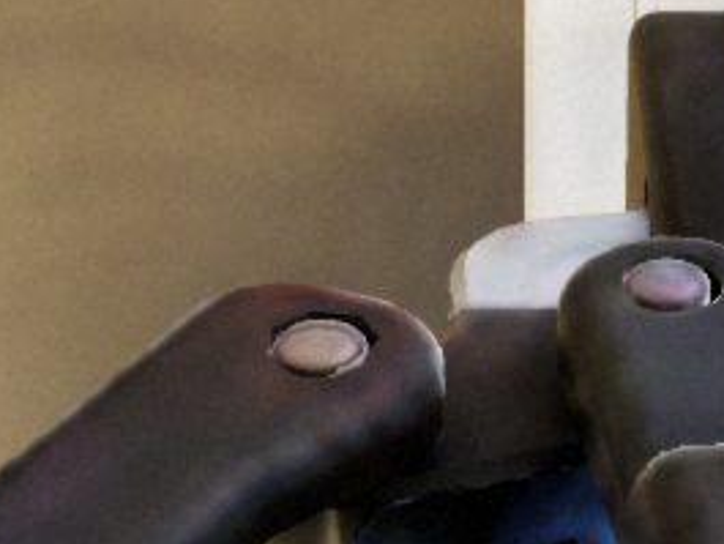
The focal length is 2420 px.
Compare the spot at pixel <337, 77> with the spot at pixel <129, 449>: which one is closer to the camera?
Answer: spot at pixel <129, 449>
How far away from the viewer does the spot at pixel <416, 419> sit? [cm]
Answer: 11.9
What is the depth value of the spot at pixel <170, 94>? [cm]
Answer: 35.4
